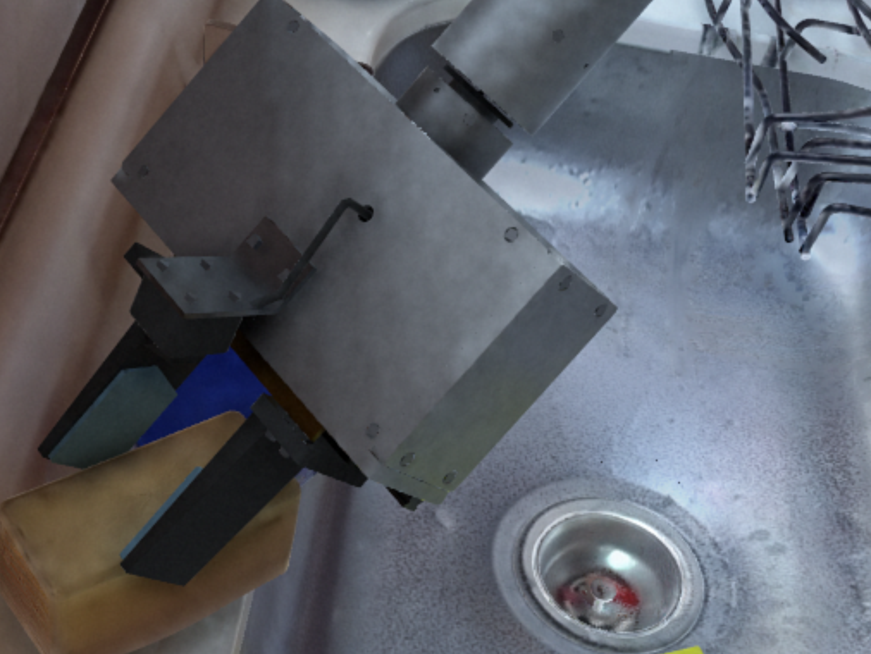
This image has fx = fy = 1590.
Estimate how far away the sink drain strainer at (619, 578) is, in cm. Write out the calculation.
Real size ≈ 7.6 cm
Edge pixels: (537, 551), (679, 598)
Size in the image = √((679 - 537)² + (598 - 551)²) = 150 px
Distance = focal length · real size / size in the image = 1590 · 7.6 / 150 = 80.6 cm
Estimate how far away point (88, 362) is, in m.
0.644
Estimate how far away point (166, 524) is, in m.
0.489
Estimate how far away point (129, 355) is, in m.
0.512
